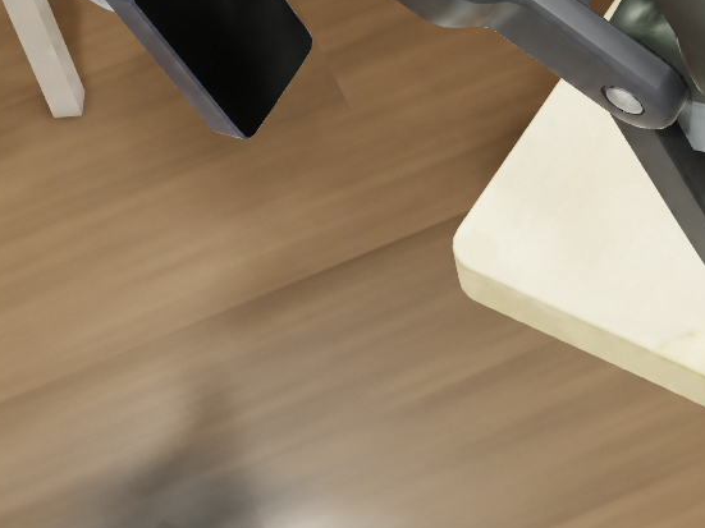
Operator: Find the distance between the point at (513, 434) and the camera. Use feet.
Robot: 5.2 ft
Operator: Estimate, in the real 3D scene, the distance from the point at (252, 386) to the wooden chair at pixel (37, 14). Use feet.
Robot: 1.2 ft
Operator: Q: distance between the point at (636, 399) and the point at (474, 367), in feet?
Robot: 0.4 ft
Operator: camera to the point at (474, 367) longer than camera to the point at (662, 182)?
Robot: Yes
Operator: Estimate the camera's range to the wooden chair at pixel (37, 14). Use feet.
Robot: 5.7 ft
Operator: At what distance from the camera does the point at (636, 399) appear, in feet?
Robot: 5.2 ft
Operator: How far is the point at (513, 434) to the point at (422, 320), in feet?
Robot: 0.4 ft
